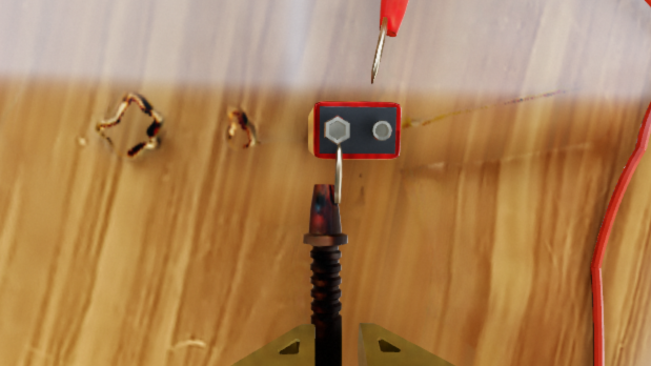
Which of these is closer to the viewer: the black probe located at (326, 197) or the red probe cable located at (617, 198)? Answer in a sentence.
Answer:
From the camera's viewpoint, the closer of the black probe located at (326, 197) and the red probe cable located at (617, 198) is the black probe.
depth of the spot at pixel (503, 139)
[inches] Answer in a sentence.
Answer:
Seen from the camera, the spot at pixel (503, 139) lies at a depth of 5.9 inches.
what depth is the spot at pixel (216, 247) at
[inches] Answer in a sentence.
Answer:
The distance from the camera to the spot at pixel (216, 247) is 5.5 inches.
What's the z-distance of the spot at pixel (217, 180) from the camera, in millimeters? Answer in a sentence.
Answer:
The spot at pixel (217, 180) is at a depth of 139 millimeters.
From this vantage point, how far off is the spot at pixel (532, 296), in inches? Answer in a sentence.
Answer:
Measured from the camera, the spot at pixel (532, 296) is 5.9 inches away.
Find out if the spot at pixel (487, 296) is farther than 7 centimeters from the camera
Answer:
yes
